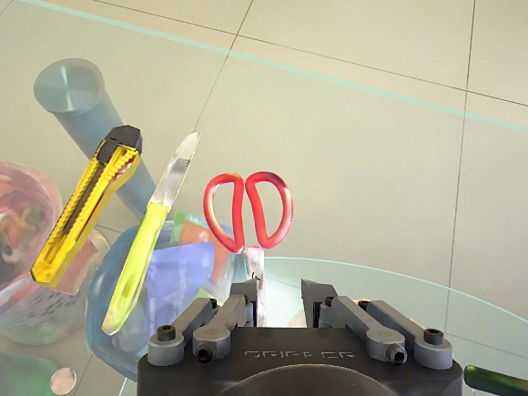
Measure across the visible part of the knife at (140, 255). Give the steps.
True size ≈ 18.0 cm
Edges: (110, 334), (187, 134)
Apparent size = sqrt((187 - 110)^2 + (334 - 134)^2) = 214 px
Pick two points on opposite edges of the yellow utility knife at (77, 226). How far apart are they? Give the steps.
True size ≈ 14.8 cm
Edges: (45, 286), (133, 127)
Apparent size = sqrt((133 - 45)^2 + (286 - 127)^2) = 182 px
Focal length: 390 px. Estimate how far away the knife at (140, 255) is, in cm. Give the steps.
Distance = focal length * true size / apparent size = 390 * 18.0 / 214 = 32.8 cm
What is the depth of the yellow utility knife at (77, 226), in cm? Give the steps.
Distance = focal length * true size / apparent size = 390 * 14.8 / 182 = 31.7 cm
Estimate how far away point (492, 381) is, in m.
0.28
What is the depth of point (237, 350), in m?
0.12
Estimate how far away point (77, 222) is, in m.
0.32
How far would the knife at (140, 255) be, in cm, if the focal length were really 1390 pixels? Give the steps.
Distance = focal length * true size / apparent size = 1390 * 18.0 / 214 = 116.9 cm
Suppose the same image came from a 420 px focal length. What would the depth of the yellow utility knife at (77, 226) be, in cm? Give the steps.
Distance = focal length * true size / apparent size = 420 * 14.8 / 182 = 34.2 cm
